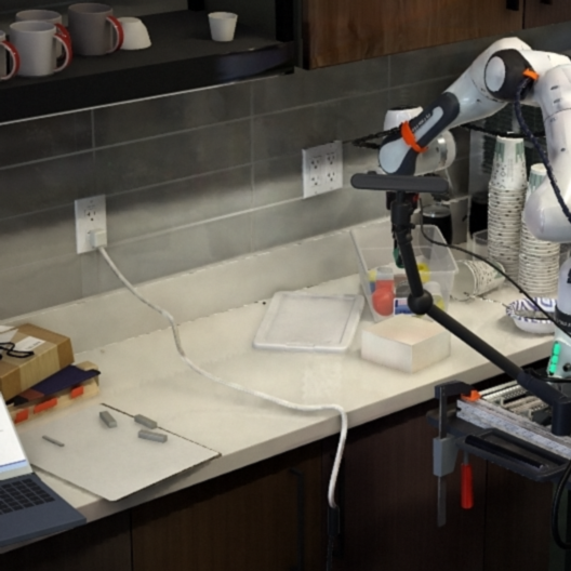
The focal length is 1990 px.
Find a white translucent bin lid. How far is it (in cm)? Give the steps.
Pixel: (295, 320)
Opposite edges: (261, 320), (357, 324)
Size in the image = √((357 - 261)² + (324 - 320)²) = 96 px
Actual size ≈ 20.6 cm
Distance = focal length · actual size / size in the image = 1990 · 20.6 / 96 = 427.0 cm
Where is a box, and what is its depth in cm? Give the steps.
Pixel: (75, 390)
Opposite edges: (48, 377), (61, 408)
Size in the image = √((61 - 48)² + (408 - 377)²) = 34 px
Actual size ≈ 6.7 cm
Distance = focal length · actual size / size in the image = 1990 · 6.7 / 34 = 392.1 cm
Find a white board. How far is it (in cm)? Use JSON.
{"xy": [106, 457], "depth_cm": 361.0}
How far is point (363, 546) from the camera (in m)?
4.02
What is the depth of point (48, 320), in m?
4.03
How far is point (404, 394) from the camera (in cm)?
394.6
